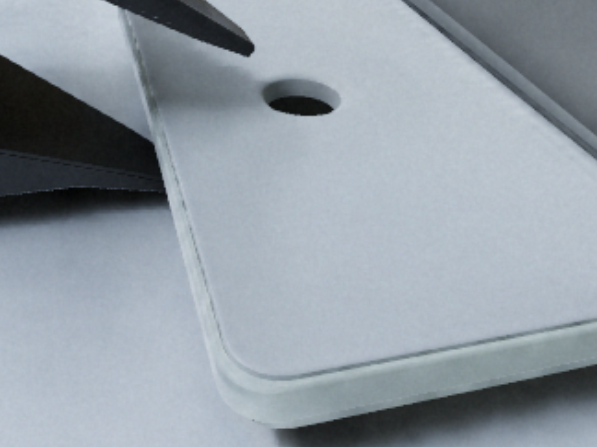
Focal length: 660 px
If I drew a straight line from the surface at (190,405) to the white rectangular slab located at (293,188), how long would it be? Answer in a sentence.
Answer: The estimated distance from the white rectangular slab located at (293,188) to the surface at (190,405) is 48 mm.
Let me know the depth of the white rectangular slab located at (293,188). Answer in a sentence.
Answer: The estimated depth of the white rectangular slab located at (293,188) from the camera is 138 mm.
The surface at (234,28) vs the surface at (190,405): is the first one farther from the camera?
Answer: Yes
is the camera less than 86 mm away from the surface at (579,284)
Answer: No
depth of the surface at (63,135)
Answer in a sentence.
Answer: Relative to the camera, the surface at (63,135) sits at a depth of 165 mm.
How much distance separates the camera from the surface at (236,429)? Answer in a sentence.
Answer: In camera coordinates, the surface at (236,429) has a depth of 122 mm.
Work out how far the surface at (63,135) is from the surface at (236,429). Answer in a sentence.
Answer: The actual distance between the surface at (63,135) and the surface at (236,429) is close to 88 mm.
